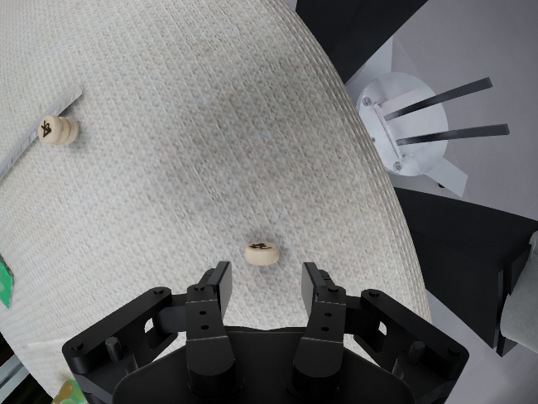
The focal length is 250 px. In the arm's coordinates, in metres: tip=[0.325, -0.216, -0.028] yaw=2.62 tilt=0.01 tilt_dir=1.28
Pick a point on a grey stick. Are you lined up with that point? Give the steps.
Grey stick: at (3, 166)
Spot straight below the gripper: (266, 265)
Offset right in the picture ≈ -0.293 m
Offset up in the picture ≈ 0.092 m
Picture right, in the arm's axes = (cos(yaw), sin(yaw)) = (cos(2.62), sin(2.62)) = (-0.867, 0.498)
Picture up, in the arm's axes = (-sin(yaw), cos(yaw)) = (-0.498, -0.867)
Move = offset right * picture right + offset up * picture up = -0.293 * (-0.867, 0.498) + 0.092 * (-0.498, -0.867) = (0.208, -0.226) m
Goal = tip + move = (0.325, -0.216) + (0.208, -0.226) = (0.533, -0.442) m
Length of the move = sqrt(0.208^2 + (-0.226)^2) = 0.307 m
Lined up (within 0.02 m)? 0.307 >= 0.02, so no
